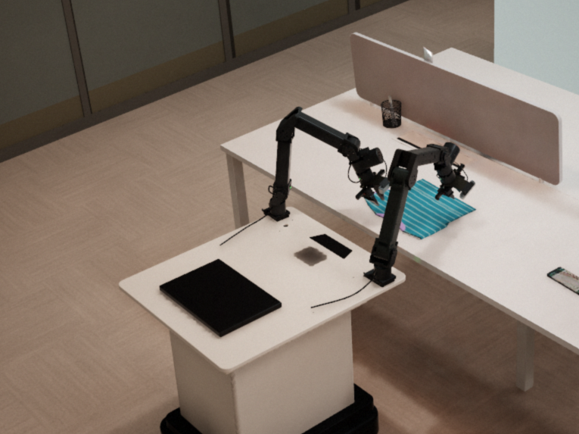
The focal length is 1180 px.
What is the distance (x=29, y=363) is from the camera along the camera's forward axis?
513.7 centimetres

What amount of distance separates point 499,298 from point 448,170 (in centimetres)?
55.3

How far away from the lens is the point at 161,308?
4072 millimetres

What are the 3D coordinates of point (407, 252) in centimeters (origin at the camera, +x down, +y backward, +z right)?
(13.0, -428.3, 43.0)

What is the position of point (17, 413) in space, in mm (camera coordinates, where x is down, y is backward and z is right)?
(812, -4849, -1121)

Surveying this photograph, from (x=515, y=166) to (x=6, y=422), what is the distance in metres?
2.310

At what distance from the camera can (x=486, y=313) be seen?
16.965 ft

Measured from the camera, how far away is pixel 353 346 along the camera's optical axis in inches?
198.68

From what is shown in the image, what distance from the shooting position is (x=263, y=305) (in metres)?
4.012

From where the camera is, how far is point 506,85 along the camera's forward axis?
17.667 feet

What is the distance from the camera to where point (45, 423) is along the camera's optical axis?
4785mm

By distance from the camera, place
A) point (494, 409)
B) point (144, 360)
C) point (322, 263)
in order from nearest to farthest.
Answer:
1. point (322, 263)
2. point (494, 409)
3. point (144, 360)

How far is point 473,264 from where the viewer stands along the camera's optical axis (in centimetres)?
417.1

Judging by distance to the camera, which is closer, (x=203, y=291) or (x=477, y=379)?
(x=203, y=291)

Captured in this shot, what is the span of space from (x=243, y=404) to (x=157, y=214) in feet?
7.315

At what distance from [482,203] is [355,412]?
3.067ft

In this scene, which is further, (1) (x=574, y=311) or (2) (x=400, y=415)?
(2) (x=400, y=415)
